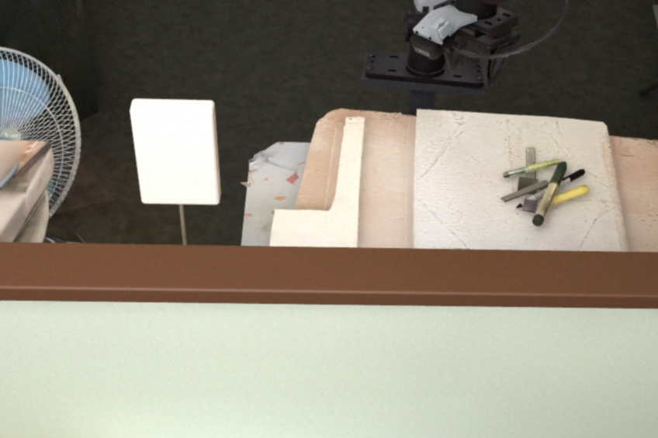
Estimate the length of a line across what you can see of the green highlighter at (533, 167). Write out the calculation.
Real span ≈ 8.6 cm
Edge pixels: (502, 176), (560, 160)
Span in pixels = sqrt((560 - 502)^2 + (176 - 160)^2) = 60 px
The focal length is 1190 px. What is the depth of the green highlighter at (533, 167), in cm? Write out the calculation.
Depth = focal length * real span / span in pixels = 1190 * 8.6 / 60 = 170.6 cm
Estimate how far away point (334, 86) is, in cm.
308.3
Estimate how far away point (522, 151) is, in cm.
180.8
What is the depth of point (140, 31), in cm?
322.3
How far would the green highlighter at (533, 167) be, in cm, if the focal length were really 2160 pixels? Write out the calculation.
Depth = focal length * real span / span in pixels = 2160 * 8.6 / 60 = 309.6 cm
